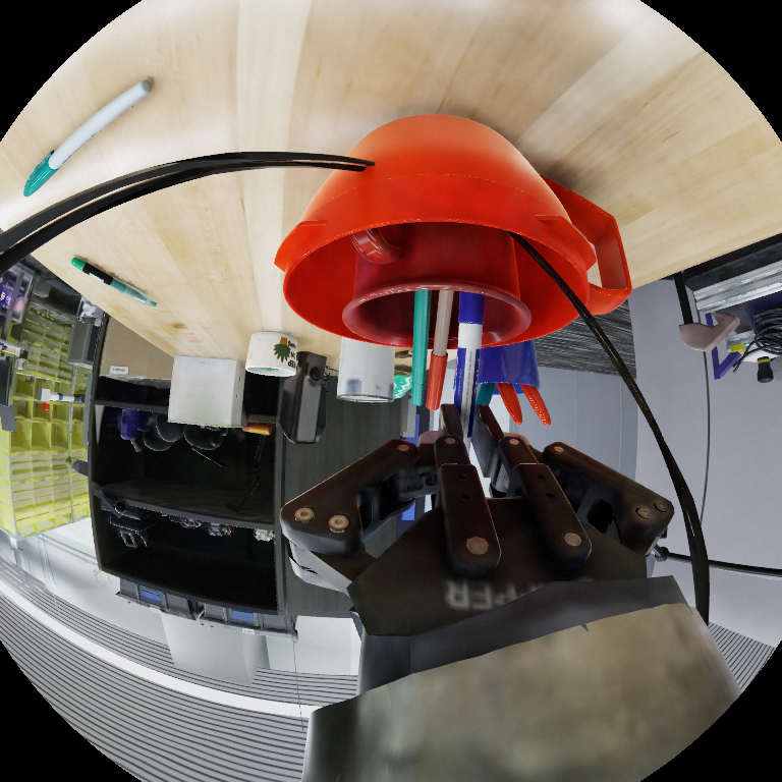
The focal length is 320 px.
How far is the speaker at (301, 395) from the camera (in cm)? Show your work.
Physical span ≈ 17.0 cm
Edge pixels: (295, 443), (308, 351)
Apparent span = √((308 - 295)² + (443 - 351)²) = 93 px
Distance = focal length · physical span / apparent span = 320 · 17.0 / 93 = 58.5 cm
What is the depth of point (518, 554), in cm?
7.0
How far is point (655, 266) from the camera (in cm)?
18.8
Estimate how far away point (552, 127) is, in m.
0.099
